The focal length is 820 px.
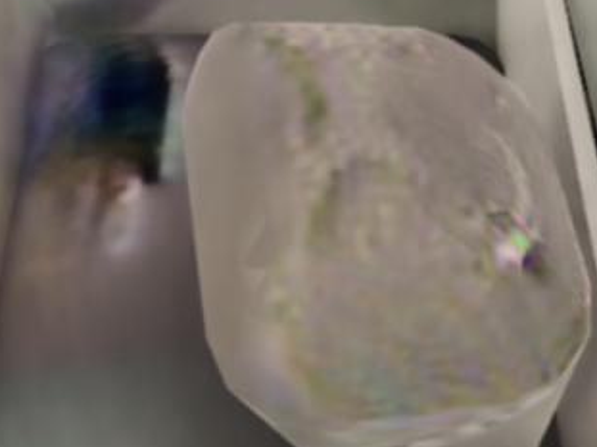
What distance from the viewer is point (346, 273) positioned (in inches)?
7.75

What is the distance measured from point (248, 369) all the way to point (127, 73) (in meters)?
0.31

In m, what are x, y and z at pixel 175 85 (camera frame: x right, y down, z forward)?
(-0.069, -0.079, 0.482)

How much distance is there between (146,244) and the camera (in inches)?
17.11

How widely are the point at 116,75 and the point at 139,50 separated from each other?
28mm

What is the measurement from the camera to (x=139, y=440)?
0.39 metres

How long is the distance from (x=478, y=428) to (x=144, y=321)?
0.716 ft

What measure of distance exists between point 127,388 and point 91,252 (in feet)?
0.25

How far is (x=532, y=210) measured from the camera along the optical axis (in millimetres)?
212

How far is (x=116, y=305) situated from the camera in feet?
1.38

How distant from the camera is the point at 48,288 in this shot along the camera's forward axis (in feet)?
1.43

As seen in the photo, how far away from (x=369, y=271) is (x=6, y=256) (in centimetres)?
32.0

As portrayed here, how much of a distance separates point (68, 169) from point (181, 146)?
0.06m

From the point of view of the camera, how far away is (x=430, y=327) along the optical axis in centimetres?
20.2

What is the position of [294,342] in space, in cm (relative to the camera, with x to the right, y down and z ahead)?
(0.0, 2.9, 20.5)

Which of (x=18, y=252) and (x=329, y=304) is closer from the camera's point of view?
(x=329, y=304)

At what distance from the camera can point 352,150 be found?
19.6cm

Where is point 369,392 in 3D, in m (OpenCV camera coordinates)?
(0.019, 0.043, 0.211)

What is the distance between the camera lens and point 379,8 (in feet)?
1.74
